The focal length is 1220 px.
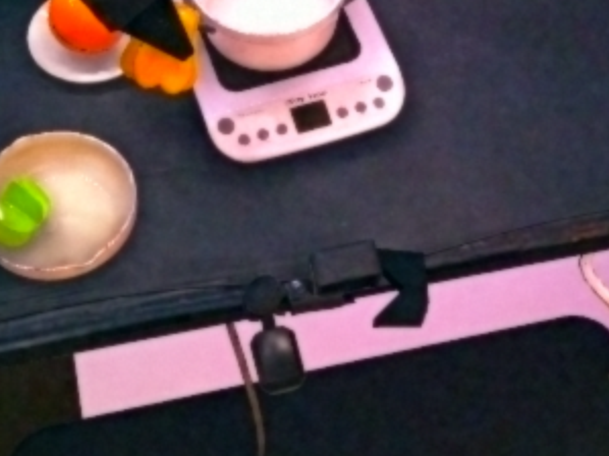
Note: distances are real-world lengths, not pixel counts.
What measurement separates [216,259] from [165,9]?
0.658 ft

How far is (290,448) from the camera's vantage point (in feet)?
3.454

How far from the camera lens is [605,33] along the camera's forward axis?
39.25 inches

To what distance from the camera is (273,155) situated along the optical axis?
915mm

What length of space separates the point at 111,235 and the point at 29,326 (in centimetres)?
8.8

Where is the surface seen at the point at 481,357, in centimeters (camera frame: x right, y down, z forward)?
(15.9, 11.6, 109.5)

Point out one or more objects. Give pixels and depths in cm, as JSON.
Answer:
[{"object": "white round pot", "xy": [245, 5], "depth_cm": 96.8}, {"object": "beige pan", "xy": [100, 184], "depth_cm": 92.3}]

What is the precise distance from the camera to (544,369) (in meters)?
1.087

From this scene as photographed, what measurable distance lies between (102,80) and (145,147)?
2.64 inches

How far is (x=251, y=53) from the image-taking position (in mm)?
910

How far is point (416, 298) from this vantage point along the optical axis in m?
0.859

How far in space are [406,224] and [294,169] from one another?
0.317ft

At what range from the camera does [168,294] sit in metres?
0.880

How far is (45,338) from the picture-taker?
86.4cm

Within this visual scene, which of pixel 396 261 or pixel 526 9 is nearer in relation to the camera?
pixel 396 261

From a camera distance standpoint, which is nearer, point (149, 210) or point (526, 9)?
point (149, 210)

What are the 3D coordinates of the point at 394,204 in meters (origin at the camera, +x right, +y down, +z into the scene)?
(0.067, -0.018, 0.915)
